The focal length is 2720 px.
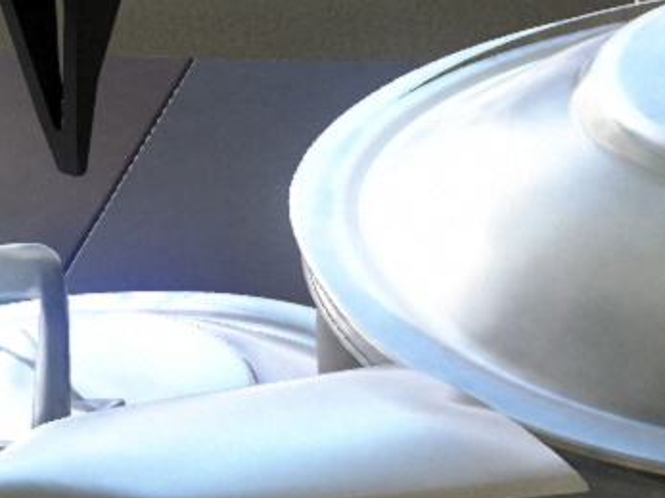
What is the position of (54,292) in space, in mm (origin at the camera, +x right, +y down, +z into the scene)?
(-65, 10, 639)

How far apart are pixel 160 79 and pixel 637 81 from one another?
1060 mm

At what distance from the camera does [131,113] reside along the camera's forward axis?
1592 millimetres

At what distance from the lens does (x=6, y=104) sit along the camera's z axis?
5.304 feet

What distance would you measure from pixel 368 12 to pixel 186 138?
717mm

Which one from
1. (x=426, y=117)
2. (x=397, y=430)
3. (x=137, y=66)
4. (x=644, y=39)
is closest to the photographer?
(x=397, y=430)

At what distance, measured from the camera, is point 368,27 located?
2.250 metres

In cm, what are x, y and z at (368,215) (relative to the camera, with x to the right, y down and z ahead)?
(0.8, -0.8, 61.3)

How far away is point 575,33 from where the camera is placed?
0.708 m

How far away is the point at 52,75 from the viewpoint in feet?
2.811

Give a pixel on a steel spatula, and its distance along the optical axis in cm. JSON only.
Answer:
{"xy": [422, 454], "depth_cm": 44.8}

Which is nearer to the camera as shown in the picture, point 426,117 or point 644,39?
point 644,39

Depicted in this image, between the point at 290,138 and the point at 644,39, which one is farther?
the point at 290,138

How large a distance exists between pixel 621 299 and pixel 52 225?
3.113 feet

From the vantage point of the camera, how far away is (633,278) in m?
0.543

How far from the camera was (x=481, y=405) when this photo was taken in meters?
0.472

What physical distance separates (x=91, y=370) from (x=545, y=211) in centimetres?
32.0

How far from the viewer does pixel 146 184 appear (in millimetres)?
1497
